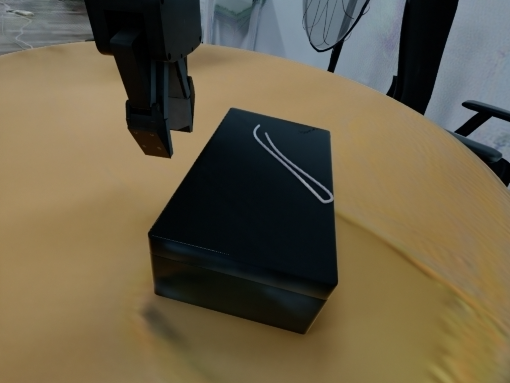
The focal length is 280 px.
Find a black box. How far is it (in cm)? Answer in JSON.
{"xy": [223, 258], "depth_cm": 19.9}
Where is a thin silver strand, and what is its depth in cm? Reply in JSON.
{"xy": [257, 138], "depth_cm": 32.8}
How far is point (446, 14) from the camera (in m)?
1.19
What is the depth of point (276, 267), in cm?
19.8
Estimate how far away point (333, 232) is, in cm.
23.4
